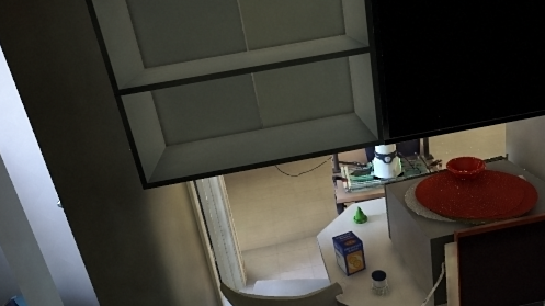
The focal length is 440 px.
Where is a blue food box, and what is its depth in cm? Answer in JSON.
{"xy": [345, 259], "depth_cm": 177.4}
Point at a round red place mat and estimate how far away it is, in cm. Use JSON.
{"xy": [496, 188], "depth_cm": 165.3}
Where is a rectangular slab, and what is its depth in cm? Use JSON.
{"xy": [477, 280], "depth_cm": 146.3}
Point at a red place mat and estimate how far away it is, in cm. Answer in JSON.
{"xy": [528, 200], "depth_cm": 154.7}
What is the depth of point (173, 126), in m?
1.49
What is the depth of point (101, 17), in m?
1.10
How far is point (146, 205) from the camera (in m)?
1.23
